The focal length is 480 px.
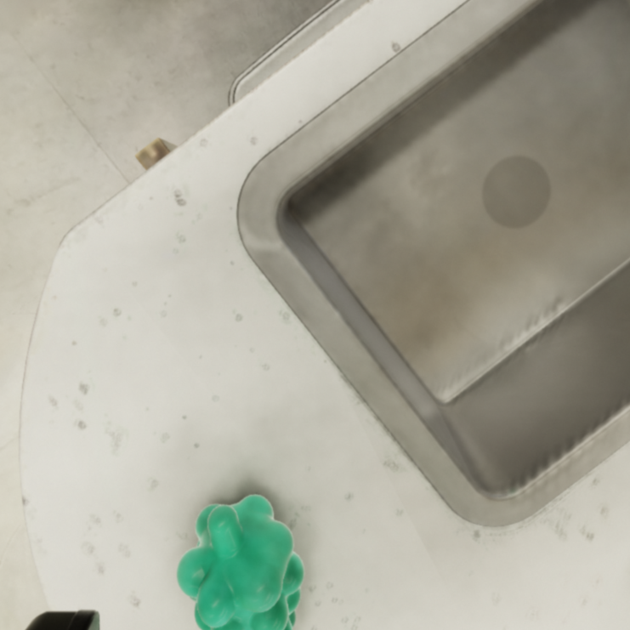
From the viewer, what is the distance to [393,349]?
0.843 ft

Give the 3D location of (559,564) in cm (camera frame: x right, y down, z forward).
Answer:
(10.7, 10.5, 23.0)

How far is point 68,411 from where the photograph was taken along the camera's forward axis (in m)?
0.184

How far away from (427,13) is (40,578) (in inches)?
10.31

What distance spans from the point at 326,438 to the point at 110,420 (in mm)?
84

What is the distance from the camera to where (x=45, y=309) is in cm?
17.2

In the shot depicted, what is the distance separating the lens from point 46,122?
648mm

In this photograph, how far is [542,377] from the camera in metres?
0.248

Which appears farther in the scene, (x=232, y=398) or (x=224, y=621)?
(x=232, y=398)

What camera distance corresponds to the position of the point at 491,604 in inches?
9.13

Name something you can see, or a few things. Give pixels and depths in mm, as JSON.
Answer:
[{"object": "green toy", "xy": [234, 582], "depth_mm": 168}]

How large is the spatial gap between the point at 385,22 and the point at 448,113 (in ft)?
0.282

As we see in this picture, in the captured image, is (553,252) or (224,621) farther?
(553,252)

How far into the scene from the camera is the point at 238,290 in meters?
0.179

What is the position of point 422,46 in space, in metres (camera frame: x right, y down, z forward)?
(0.038, -0.098, 0.159)

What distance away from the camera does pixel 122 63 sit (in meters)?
0.636

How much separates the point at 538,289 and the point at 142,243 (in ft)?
0.682
